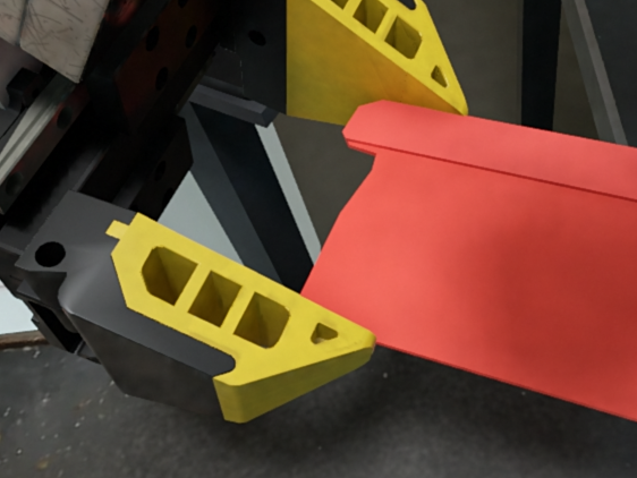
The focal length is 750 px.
Measure the red plastic scraper located at (x=551, y=307) to pixel (x=444, y=394), straight line.
=> The distance is about 6.0 inches.
Measure pixel (x=303, y=126) to pixel (x=280, y=154), straight line.
=> The distance is about 18.0 inches.
Measure pixel (x=413, y=398) to pixel (x=203, y=315), straight line.
=> The distance is about 6.6 inches.
Measure pixel (x=283, y=14) to pixel (x=363, y=22), straight line.
=> The distance is about 1.0 inches.
Compute the depth of pixel (x=303, y=126) in camera coordinates.
=> Looks like 65.4 inches.
What's farther from the viewpoint: the red plastic scraper located at (x=551, y=307) or pixel (x=283, y=14)?
=> Pixel (x=283, y=14) is further away.
Pixel (x=413, y=398) vs pixel (x=363, y=22): is the first one farther from the camera?
=> Yes
Guess how far pixel (x=280, y=154) is from the lens.
=> It's roughly 47.9 inches from the lens.
